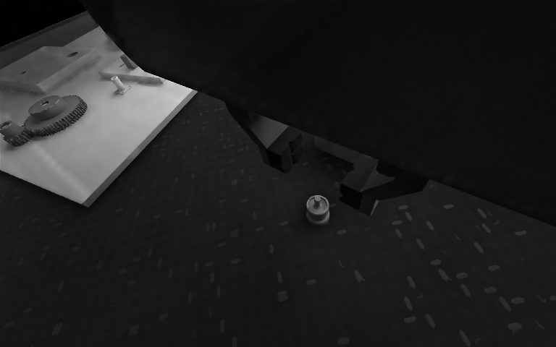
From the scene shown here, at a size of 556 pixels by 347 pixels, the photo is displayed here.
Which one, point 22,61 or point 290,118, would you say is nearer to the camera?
point 290,118

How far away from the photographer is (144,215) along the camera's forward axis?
0.170m

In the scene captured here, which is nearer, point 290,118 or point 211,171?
point 290,118

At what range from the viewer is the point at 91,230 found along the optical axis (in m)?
0.169

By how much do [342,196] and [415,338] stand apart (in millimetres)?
75

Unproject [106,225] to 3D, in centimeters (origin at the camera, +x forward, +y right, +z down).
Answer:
(17.0, -13.1, 3.9)

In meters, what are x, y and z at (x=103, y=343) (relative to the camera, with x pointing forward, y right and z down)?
(0.122, -0.096, 0.093)

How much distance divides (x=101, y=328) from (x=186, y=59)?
153 millimetres

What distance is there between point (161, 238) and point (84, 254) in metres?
0.057

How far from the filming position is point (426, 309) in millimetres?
108

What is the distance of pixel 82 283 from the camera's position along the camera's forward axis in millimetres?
145

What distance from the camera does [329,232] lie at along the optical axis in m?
0.138

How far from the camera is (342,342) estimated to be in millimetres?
105

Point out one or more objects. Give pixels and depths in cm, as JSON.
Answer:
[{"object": "grey stepped cylinder", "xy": [318, 212], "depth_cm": 13.1}, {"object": "large grey gear", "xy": [69, 106], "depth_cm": 25.8}, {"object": "small grey gear", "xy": [11, 130], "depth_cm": 23.3}]

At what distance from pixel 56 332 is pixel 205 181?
12.2 cm

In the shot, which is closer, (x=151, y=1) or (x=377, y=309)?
(x=151, y=1)

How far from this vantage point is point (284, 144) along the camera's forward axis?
0.357ft

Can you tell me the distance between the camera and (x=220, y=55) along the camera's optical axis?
64mm
